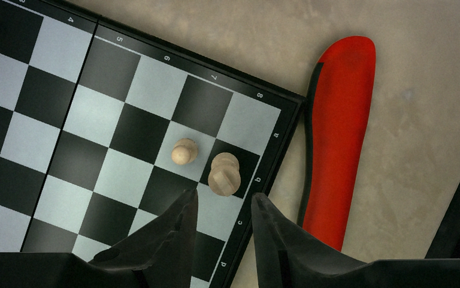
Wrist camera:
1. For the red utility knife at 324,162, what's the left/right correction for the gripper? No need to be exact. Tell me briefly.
Roughly 3 inches to the right.
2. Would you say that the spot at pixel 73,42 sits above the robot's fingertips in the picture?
Yes.
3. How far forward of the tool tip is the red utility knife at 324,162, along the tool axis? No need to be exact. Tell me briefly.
Approx. 2 inches.
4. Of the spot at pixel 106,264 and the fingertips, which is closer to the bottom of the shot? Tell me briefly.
The spot at pixel 106,264 is closer to the bottom edge than the fingertips.
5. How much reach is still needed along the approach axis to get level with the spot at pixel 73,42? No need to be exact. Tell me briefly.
Roughly 4 inches ahead of the tips.
